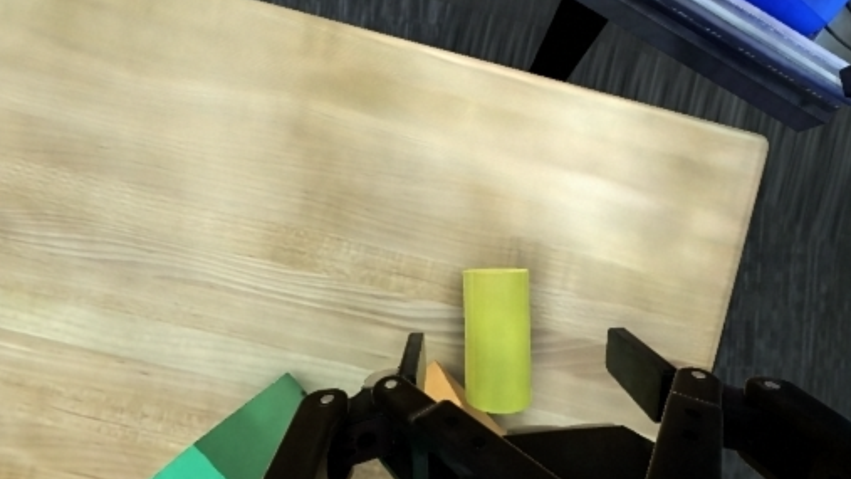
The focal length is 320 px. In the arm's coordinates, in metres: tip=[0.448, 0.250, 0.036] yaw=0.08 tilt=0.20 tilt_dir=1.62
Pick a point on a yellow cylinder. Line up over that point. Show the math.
Yellow cylinder: at (494, 303)
Where the gripper would land: (508, 332)
Gap right in the image ≈ -0.008 m
Gap up in the image ≈ 0.017 m
Image right, in the arm's axes = (cos(yaw), sin(yaw)) = (cos(0.08), sin(0.08)) = (0.997, 0.080)
Image up, in the arm's axes = (-sin(yaw), cos(yaw)) = (-0.080, 0.997)
Move = gap right · image right + gap up · image up = -0.008 · (0.997, 0.080) + 0.017 · (-0.080, 0.997) = (-0.009, 0.016) m
Target = tip + move = (0.448, 0.250) + (-0.009, 0.016) = (0.439, 0.266) m
Distance to move = √((-0.009)² + 0.016²) = 0.018 m
Lined up to begin with (within 0.02 m)? 0.018 < 0.02, so yes
